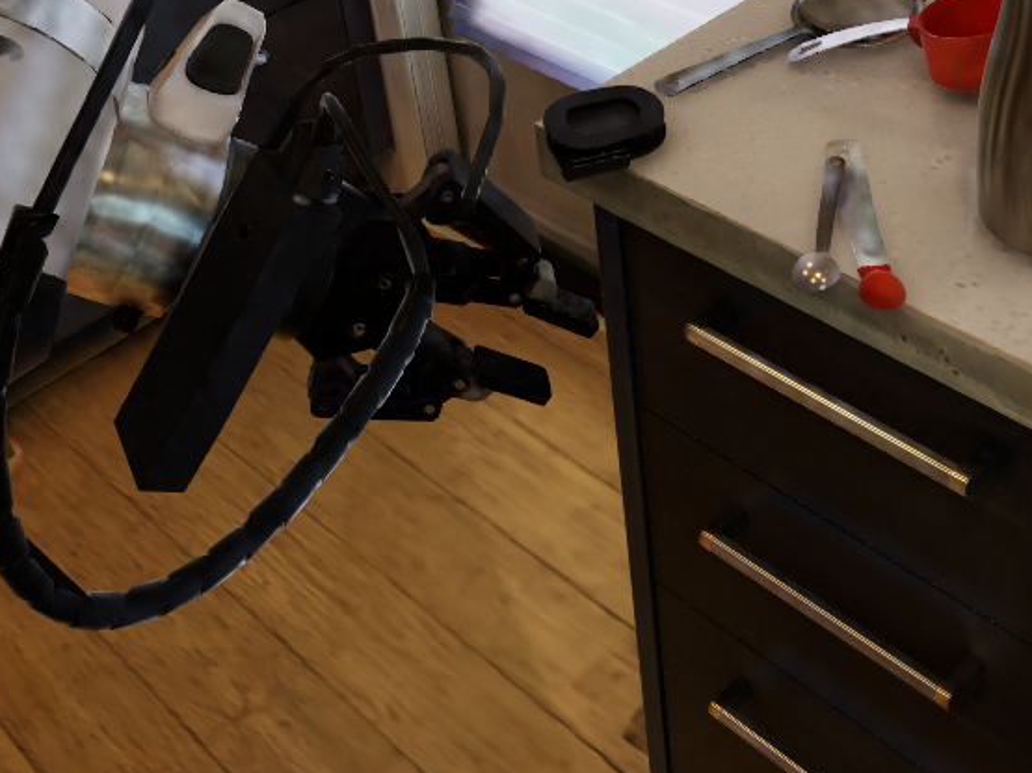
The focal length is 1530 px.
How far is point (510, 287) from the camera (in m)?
0.652
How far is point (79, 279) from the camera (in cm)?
58.9
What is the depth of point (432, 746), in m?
1.581
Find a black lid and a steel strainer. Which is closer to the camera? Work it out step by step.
Black lid: at (586, 149), depth ≈ 77.5 cm
Steel strainer: at (815, 8), depth ≈ 86.8 cm
Depths: 77.5 < 86.8
Closer: black lid
